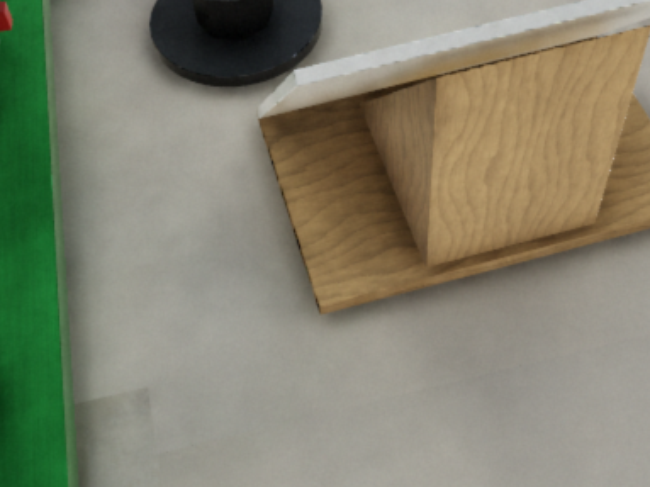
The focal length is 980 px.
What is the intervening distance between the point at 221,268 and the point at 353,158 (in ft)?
0.208

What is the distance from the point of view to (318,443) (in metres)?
0.303

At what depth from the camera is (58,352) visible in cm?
30.9

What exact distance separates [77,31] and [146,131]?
0.225 feet

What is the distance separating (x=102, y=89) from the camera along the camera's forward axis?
0.393 metres

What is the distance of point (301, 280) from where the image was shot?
336 millimetres

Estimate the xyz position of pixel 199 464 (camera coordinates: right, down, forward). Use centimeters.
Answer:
(-3.8, 6.7, 30.1)

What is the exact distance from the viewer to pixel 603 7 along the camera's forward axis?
0.244m

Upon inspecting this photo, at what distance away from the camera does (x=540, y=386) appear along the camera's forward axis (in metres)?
0.310

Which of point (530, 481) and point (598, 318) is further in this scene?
point (598, 318)

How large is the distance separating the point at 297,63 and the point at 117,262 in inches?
4.40

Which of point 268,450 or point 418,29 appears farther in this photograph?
point 418,29

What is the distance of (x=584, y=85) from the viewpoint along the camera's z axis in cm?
27.5

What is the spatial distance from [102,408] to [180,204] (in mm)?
83

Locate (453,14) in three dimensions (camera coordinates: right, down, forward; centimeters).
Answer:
(5.3, -9.5, 40.7)

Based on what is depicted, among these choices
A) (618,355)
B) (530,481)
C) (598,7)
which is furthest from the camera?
(618,355)

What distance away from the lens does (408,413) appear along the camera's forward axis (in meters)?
0.307
